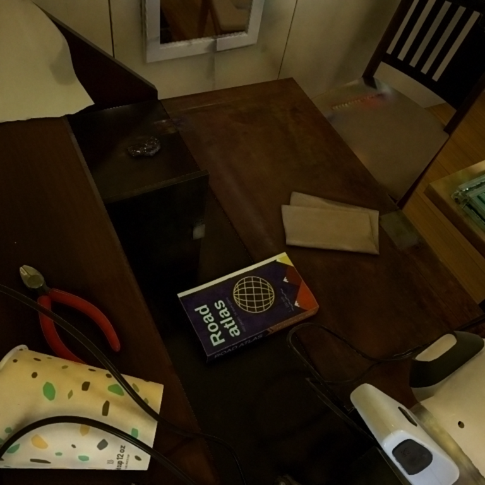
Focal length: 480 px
- farther from camera (the chair vs the shiny crumpled wrapper): the chair
- the cable near column 187, row 432 distance from lens: 37 centimeters
- the folded paper near column 307, row 227 span: 18 centimeters
